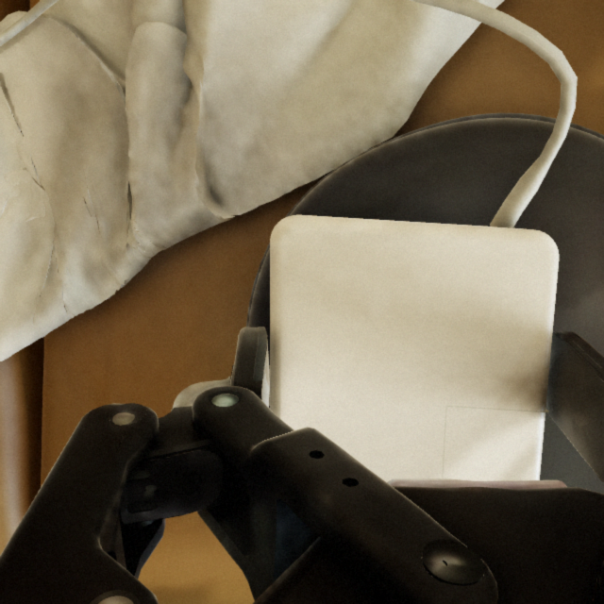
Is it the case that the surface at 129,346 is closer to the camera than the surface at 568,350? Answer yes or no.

No

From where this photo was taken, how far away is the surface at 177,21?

Close to 23.6 cm.

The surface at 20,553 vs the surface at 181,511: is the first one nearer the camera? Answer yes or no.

Yes

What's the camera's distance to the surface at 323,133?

It's 24.1 cm away.

